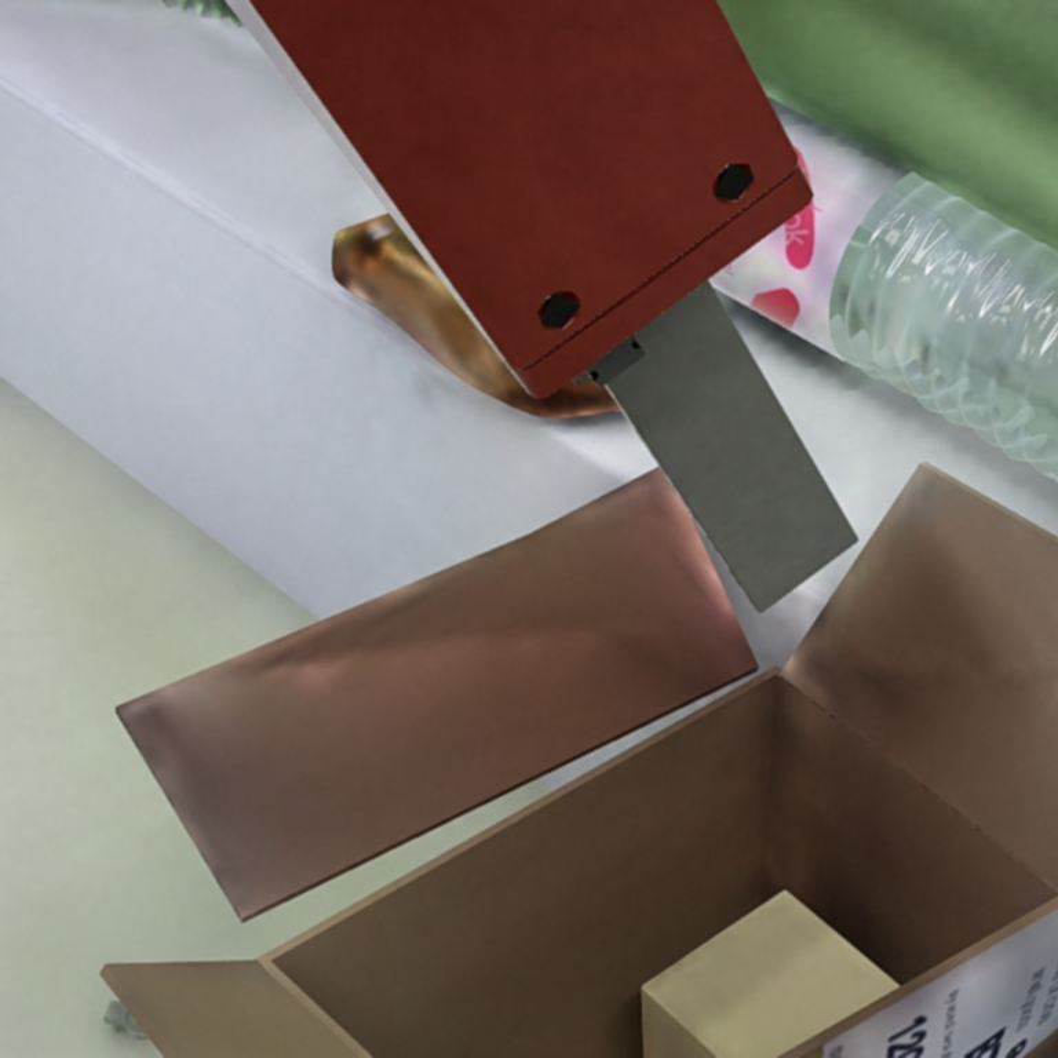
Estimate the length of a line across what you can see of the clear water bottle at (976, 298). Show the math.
True span ≈ 5.3 cm
Edges: (920, 402), (1016, 228)
Span in the image = √((1016 − 920)² + (402 − 228)²) = 199 px
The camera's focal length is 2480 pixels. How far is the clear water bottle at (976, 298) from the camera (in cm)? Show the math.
Distance from the camera = focal length × true span ÷ span in the image = 2480 × 5.3 ÷ 199 = 66.1 cm
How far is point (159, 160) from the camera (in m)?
0.78
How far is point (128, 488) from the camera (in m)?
0.88
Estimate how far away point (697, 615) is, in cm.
62.1
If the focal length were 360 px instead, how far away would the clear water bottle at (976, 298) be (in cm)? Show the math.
Distance from the camera = focal length × true span ÷ span in the image = 360 × 5.3 ÷ 199 = 9.6 cm
